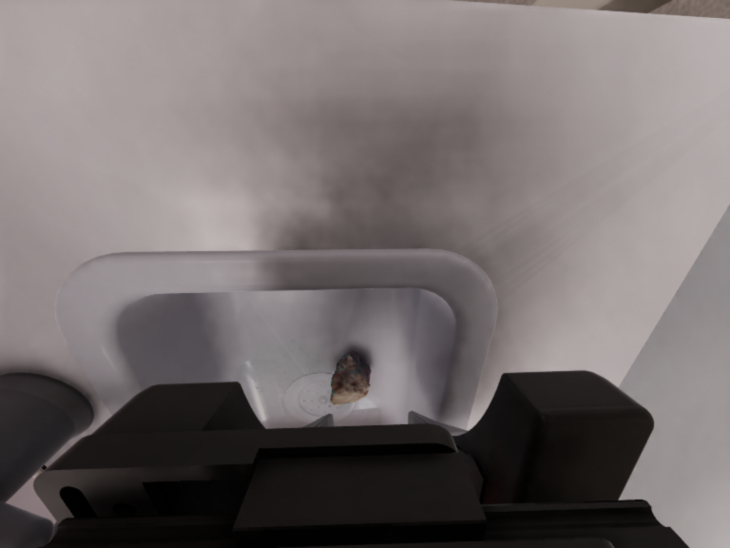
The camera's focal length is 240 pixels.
gap fingertips pixel (283, 375): 3 inches
pixel (191, 294) depth value: 6 inches
fingertip move to pixel (687, 399): right: 8 inches, then up: 0 inches, then forward: 0 inches
Up/down to aim the jaws at pixel (191, 294) (camera frame): up
pixel (191, 294) offset from gripper (L/R): left: 4 inches
